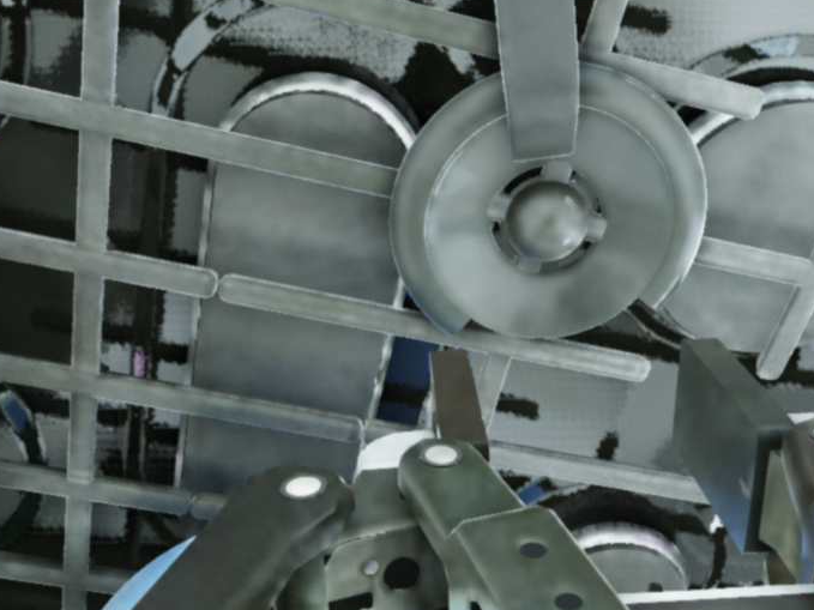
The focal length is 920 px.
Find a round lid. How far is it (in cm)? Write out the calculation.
Position in the image: (448, 288)
Edge pixels: (457, 93), (704, 178)
Size in pixels = √((704 − 457)² + (178 − 93)²) = 261 px
Real size ≈ 8.4 cm
Distance from the camera = focal length × real size / size in pixels = 920 × 8.4 / 261 = 29.6 cm
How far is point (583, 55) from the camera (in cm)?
28.2
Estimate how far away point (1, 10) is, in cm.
32.5
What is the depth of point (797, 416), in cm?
14.4
